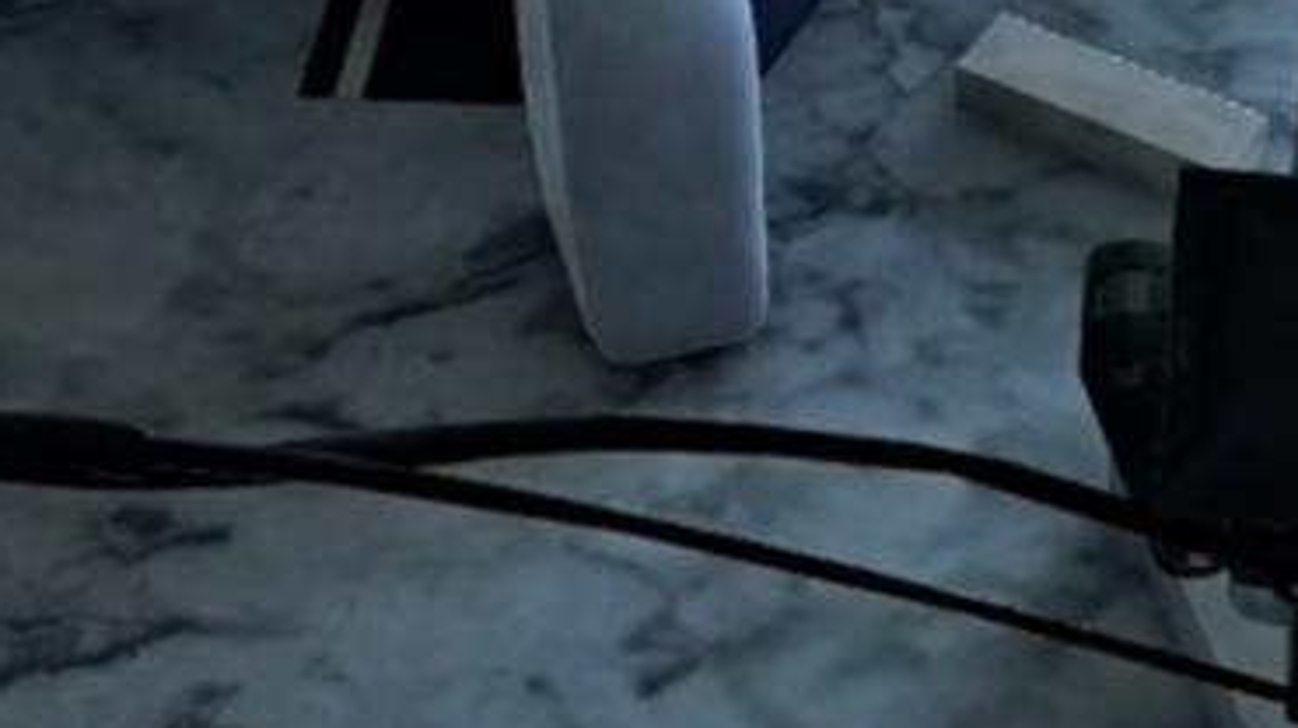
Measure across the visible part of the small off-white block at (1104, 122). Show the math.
Actual size ≈ 2.7 cm
Edge pixels: (1090, 160), (1128, 63)
Size in pixels = √((1128 - 1090)² + (160 - 63)²) = 104 px
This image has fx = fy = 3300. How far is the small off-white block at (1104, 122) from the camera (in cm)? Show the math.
Distance from the camera = focal length × actual size / size in pixels = 3300 × 2.7 / 104 = 85.7 cm
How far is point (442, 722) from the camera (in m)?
0.698
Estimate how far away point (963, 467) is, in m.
0.520
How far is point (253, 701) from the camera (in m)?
0.703
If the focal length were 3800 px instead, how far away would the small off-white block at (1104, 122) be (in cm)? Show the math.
Distance from the camera = focal length × actual size / size in pixels = 3800 × 2.7 / 104 = 98.7 cm
